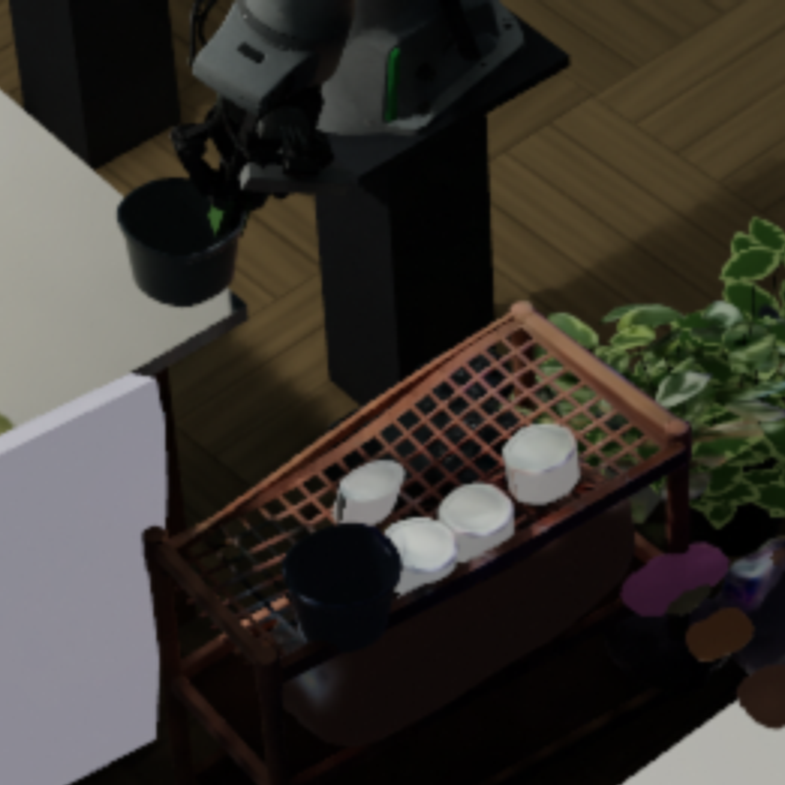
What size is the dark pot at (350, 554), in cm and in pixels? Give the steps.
True size ≈ 10.5 cm
Edges: (342, 523), (342, 652)
Size in the image = 652 - 523 = 129 px
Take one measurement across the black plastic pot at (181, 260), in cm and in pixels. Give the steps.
True size ≈ 10.1 cm
Edges: (181, 178), (181, 306)
Size in the image = 306 - 178 = 128 px
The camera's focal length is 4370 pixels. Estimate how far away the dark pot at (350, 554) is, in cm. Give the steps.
Distance = focal length × true size / size in the image = 4370 × 10.5 / 129 = 355.7 cm
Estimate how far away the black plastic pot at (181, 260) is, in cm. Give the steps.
Distance = focal length × true size / size in the image = 4370 × 10.1 / 128 = 344.8 cm
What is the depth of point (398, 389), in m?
3.650
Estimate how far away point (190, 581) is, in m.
3.517
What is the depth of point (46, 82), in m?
4.333
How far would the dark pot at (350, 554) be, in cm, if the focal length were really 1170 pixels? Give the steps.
Distance = focal length × true size / size in the image = 1170 × 10.5 / 129 = 95.2 cm
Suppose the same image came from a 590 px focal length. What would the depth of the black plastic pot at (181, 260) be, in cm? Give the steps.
Distance = focal length × true size / size in the image = 590 × 10.1 / 128 = 46.6 cm
